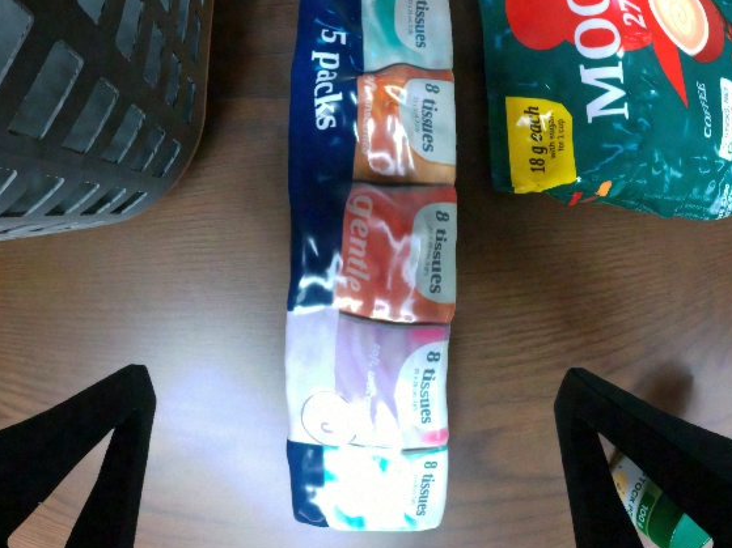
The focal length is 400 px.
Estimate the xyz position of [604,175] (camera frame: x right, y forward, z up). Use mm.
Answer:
(113, 161, 46)

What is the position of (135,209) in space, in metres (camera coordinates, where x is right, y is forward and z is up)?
(-0.107, 0.162, 0.029)

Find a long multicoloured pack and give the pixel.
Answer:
(351,256)

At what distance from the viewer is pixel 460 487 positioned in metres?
0.220

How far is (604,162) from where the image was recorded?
16.0cm

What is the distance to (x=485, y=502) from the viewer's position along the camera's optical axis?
22.2 centimetres

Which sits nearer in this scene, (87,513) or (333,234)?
(87,513)

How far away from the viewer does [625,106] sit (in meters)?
0.154

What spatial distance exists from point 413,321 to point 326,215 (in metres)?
0.052

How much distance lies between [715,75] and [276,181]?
264 millimetres

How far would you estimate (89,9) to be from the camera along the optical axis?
0.167m

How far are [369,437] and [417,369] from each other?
0.035 meters

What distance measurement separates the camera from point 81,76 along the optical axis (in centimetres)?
6.8

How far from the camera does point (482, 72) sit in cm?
20.9

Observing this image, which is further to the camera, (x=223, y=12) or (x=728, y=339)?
(x=728, y=339)

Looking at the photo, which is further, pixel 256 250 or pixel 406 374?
pixel 256 250

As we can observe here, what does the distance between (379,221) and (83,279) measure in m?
0.188

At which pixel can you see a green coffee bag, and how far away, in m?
(639, 88), 0.150 m

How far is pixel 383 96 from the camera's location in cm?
14.5
